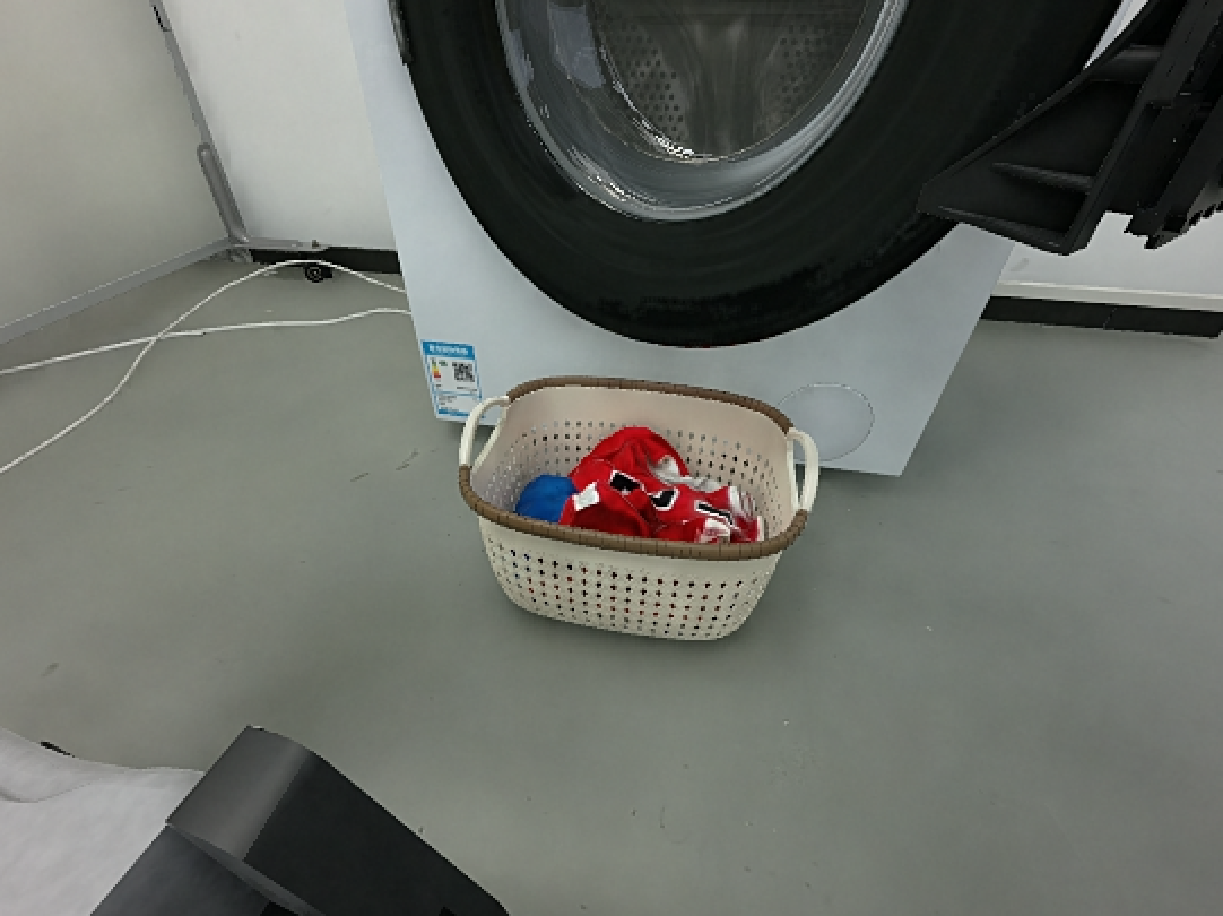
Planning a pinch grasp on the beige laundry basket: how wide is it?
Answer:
Around 0.271m across.
